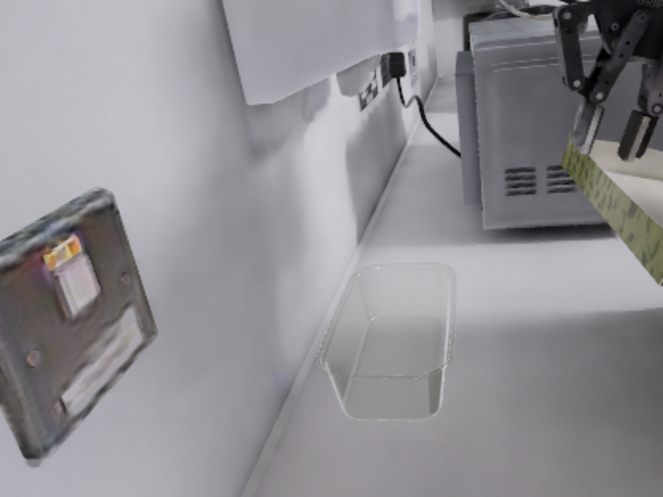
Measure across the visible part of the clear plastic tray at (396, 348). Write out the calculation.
Actual span ≈ 10.9 cm
Edge pixels: (322, 341), (453, 341)
Apparent span = 453 - 322 = 131 px
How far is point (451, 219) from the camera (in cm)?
80.6
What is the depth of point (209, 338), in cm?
35.1
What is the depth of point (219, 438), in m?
0.355
